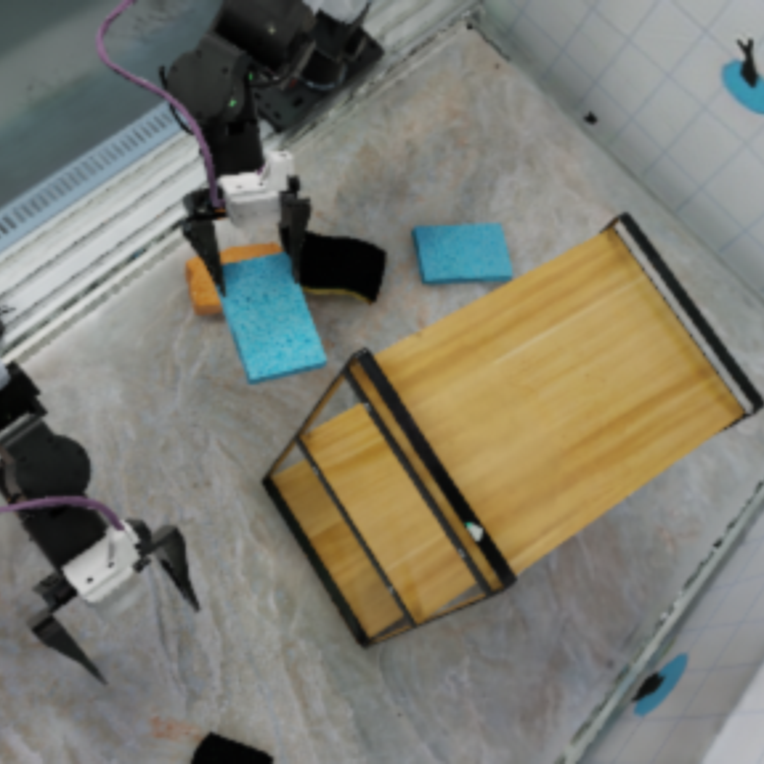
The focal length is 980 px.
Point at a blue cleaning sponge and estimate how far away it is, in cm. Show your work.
Location: (277, 327)
Edge pixels: (248, 260), (288, 376)
Apparent size = sqrt((288 - 248)^2 + (376 - 260)^2) = 123 px
True size: about 12.1 cm
Depth = focal length * true size / apparent size = 980 * 12.1 / 123 = 96.4 cm
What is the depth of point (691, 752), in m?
0.91
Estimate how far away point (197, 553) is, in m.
1.01
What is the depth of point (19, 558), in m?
0.96
